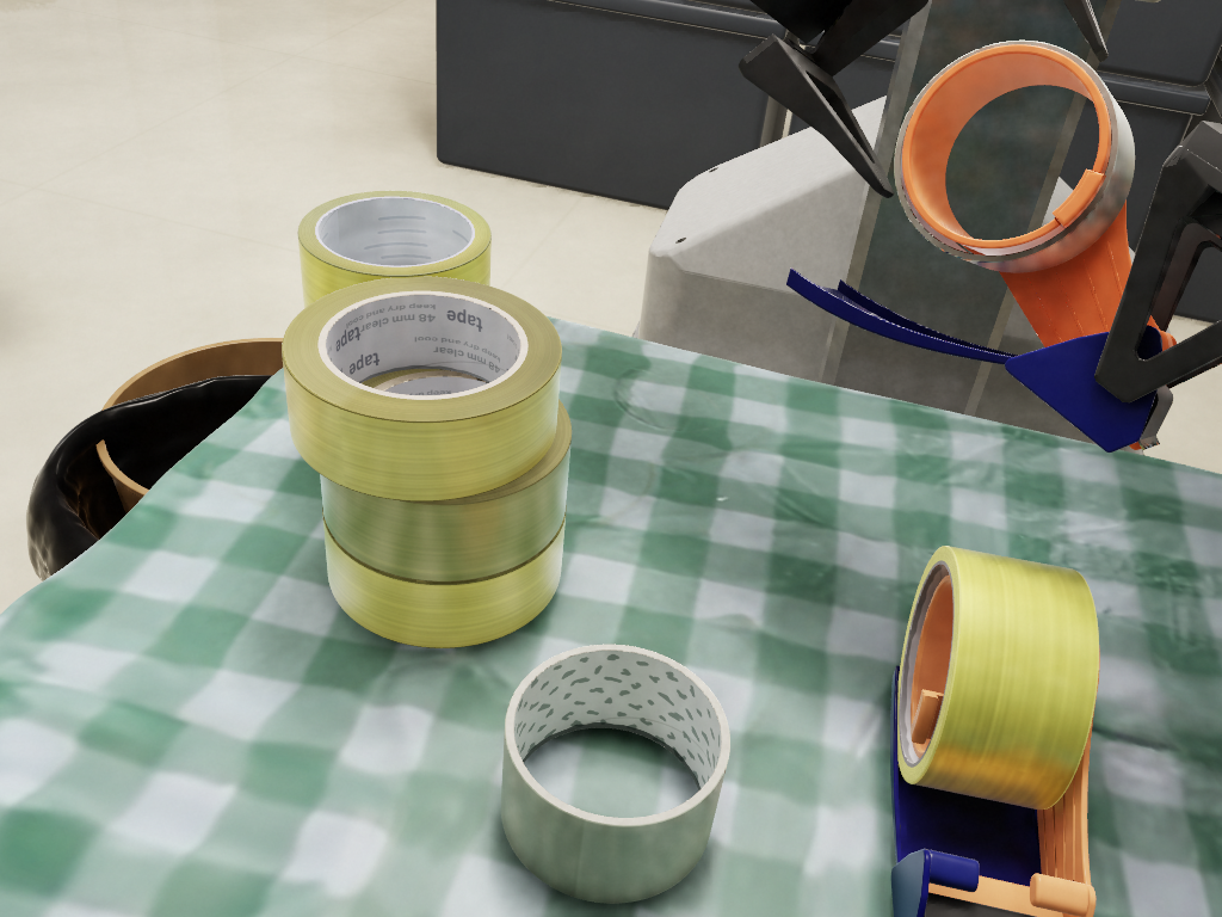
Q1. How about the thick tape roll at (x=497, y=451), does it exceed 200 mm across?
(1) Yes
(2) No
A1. (2) No

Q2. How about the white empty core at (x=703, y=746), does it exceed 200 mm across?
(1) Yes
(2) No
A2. (2) No

